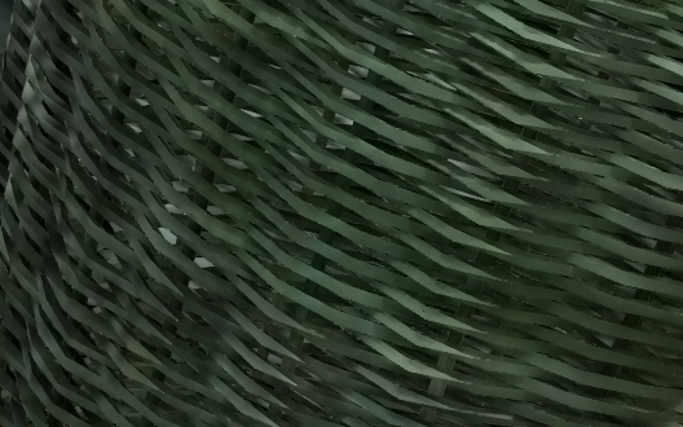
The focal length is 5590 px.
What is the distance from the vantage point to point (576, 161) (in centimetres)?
102.0

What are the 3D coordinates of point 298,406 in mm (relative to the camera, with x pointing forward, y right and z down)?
(1062, -8, 37)

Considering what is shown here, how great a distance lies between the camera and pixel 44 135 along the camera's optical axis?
1.11 metres

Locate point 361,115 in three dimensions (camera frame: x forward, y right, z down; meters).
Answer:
(1.029, 0.004, -0.018)

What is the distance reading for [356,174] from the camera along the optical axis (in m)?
1.03

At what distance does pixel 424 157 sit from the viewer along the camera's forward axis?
1.03m

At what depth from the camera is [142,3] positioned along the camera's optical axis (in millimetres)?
1068

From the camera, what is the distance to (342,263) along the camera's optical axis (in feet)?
3.42

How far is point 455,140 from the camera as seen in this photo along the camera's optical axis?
1025 millimetres

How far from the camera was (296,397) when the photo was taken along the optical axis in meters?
1.28

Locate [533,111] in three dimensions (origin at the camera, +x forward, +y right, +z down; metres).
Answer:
(1.018, 0.035, -0.018)

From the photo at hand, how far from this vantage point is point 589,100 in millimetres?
1268
